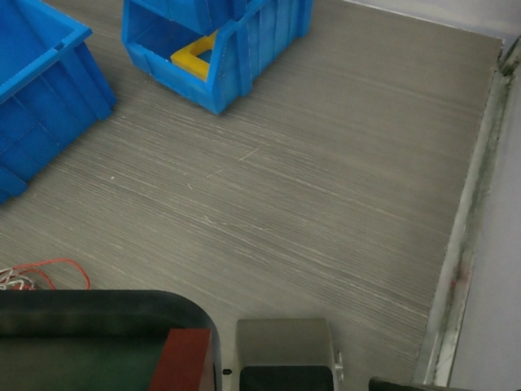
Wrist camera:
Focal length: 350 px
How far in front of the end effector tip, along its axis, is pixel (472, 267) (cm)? 25.6 cm
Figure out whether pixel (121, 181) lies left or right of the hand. left
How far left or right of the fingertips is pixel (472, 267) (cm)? right by 24.4 cm
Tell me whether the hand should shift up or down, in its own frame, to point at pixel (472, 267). down
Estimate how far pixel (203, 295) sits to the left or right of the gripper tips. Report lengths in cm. left by 5.8 cm
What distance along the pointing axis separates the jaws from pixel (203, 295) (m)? 0.199 m
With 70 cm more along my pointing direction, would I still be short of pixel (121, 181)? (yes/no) no
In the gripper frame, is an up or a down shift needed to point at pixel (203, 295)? down
